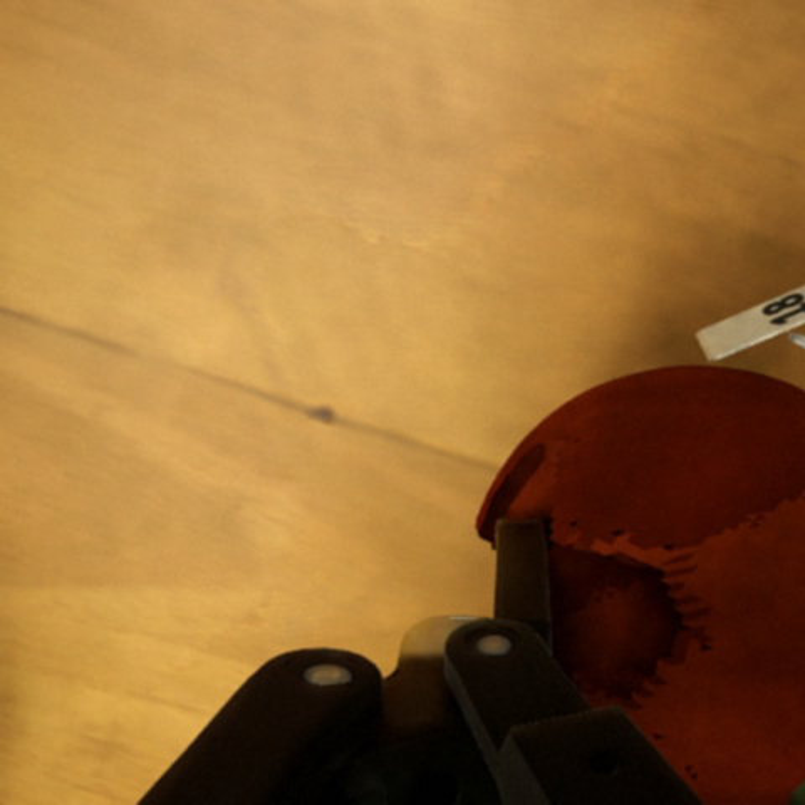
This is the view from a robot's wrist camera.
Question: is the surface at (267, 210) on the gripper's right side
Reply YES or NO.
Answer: NO.

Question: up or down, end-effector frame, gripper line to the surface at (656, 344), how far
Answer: Up 18 mm.

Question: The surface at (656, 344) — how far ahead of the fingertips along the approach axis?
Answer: Approx. 98 mm.

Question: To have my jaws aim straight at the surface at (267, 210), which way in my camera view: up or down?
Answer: Up.

